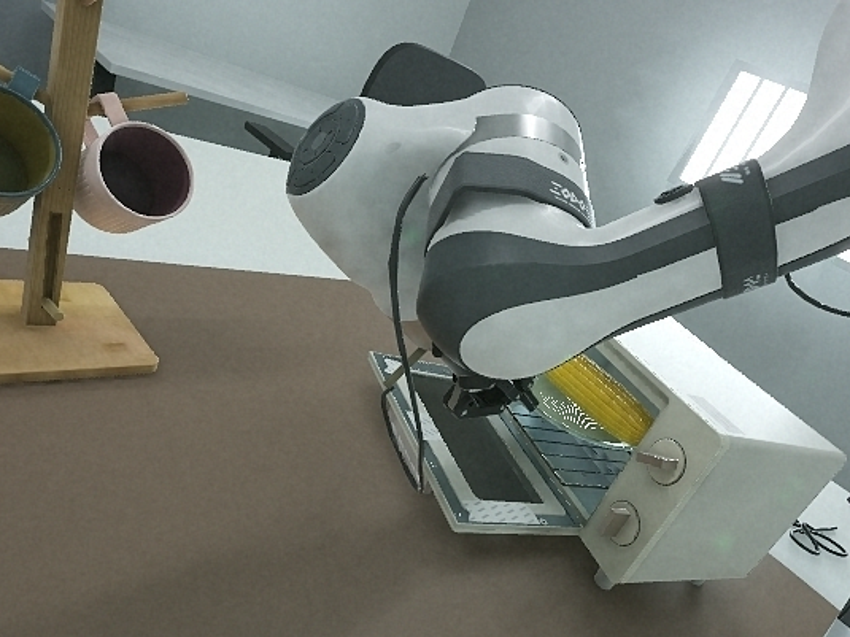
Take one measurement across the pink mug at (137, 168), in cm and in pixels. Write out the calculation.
Real span ≈ 10.2 cm
Edge pixels: (128, 233), (144, 122)
Span in pixels = sqrt((144 - 128)^2 + (233 - 122)^2) = 112 px
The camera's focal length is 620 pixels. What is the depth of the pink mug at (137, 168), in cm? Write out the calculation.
Depth = focal length * real span / span in pixels = 620 * 10.2 / 112 = 56.5 cm
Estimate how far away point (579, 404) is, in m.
0.69
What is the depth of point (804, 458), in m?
0.56
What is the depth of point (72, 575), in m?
0.40
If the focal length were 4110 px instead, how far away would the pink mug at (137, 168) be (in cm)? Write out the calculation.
Depth = focal length * real span / span in pixels = 4110 * 10.2 / 112 = 374.3 cm
